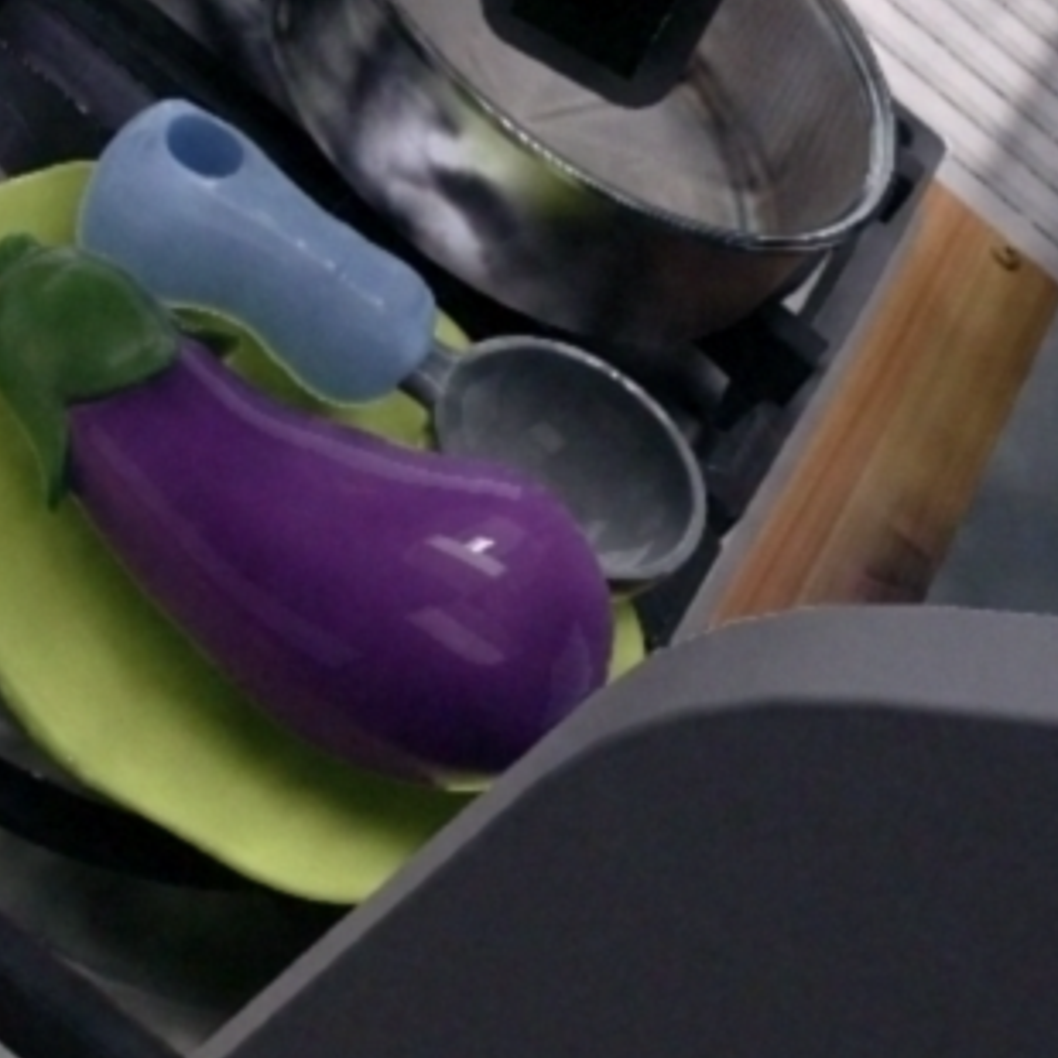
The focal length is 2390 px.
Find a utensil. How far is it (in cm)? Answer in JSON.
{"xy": [231, 255], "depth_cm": 27.0}
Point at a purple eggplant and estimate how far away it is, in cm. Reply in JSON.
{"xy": [426, 573], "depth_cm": 23.8}
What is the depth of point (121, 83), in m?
0.34
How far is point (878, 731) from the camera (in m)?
0.13
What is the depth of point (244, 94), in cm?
34.5
